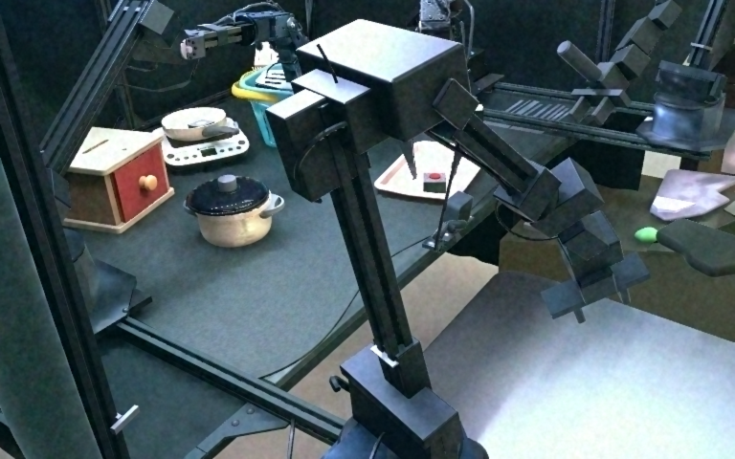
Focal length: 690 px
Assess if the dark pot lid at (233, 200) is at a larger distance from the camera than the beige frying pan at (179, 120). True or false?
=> false
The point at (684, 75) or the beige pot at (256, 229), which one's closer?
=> the beige pot at (256, 229)
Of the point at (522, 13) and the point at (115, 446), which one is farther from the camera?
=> the point at (522, 13)
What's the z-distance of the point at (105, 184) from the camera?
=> 1.009m
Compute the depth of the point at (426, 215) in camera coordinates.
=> 1.054m
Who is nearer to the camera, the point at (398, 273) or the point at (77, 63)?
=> the point at (398, 273)
